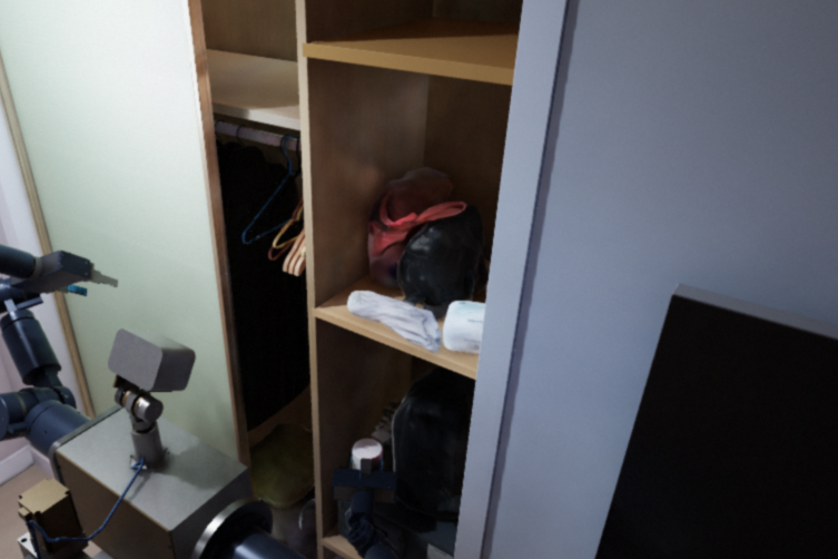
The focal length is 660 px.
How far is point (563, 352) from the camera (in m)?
1.048
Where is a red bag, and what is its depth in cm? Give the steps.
Location: (413, 192)
Endpoints: (369, 263), (445, 173)
Span in pixels = sqrt((445 - 369)^2 + (263 - 173)^2) = 118 px
Actual span: about 28.5 cm
Distance = focal length * actual span / span in pixels = 660 * 28.5 / 118 = 159.4 cm
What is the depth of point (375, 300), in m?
1.413
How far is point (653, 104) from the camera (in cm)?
81.9
